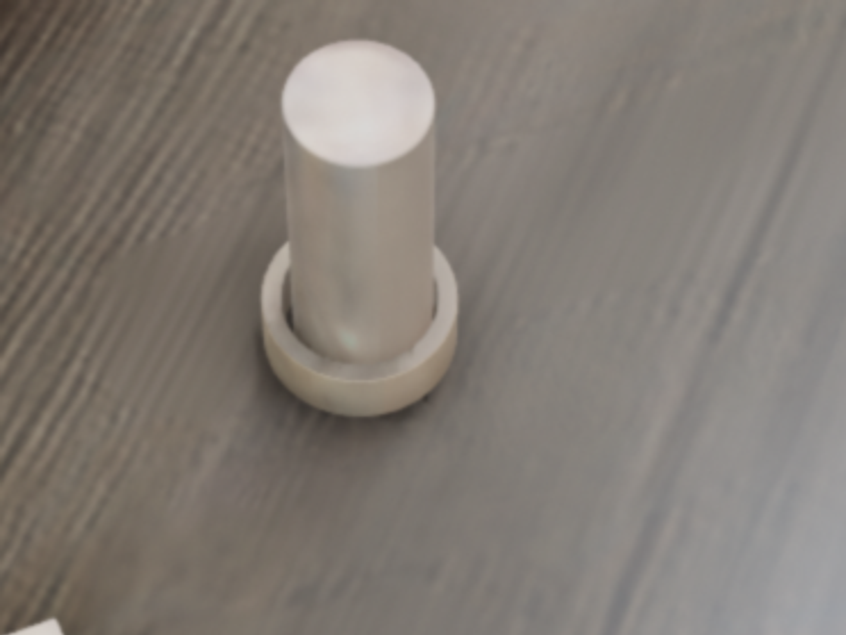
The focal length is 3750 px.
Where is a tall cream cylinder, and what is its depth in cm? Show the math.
Location: (367, 274)
Edge pixels: (286, 202), (433, 202)
Apparent size = 433 - 286 = 147 px
Physical size ≈ 2.9 cm
Distance = focal length · physical size / apparent size = 3750 · 2.9 / 147 = 74.0 cm
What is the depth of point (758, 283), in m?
0.815
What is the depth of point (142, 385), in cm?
79.2
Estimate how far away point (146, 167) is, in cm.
81.7
